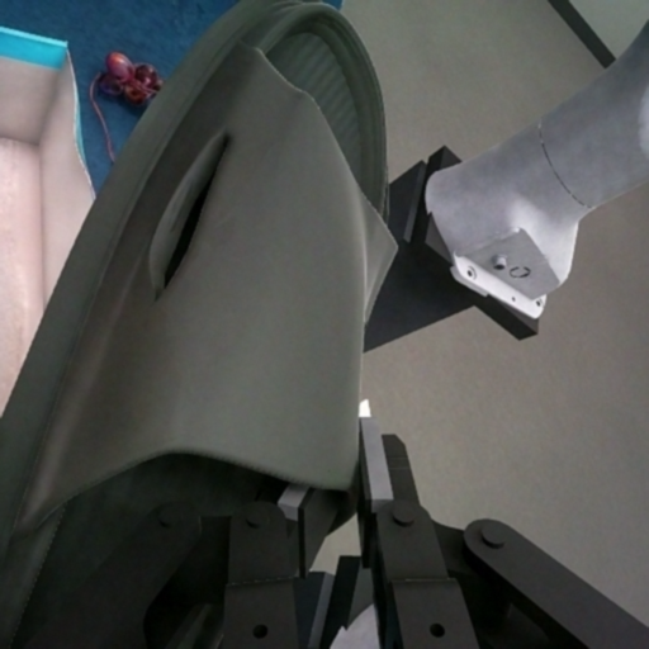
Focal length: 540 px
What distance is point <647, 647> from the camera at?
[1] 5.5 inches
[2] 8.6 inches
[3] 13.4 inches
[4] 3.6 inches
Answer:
4
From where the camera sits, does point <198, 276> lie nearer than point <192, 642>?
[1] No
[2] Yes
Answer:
2
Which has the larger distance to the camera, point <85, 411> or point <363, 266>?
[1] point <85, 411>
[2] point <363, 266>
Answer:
2
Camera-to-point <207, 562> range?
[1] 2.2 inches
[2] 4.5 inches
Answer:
2
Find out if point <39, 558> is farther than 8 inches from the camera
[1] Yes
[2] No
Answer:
2
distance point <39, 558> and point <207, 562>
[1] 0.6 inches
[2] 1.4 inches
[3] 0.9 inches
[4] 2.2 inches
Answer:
2
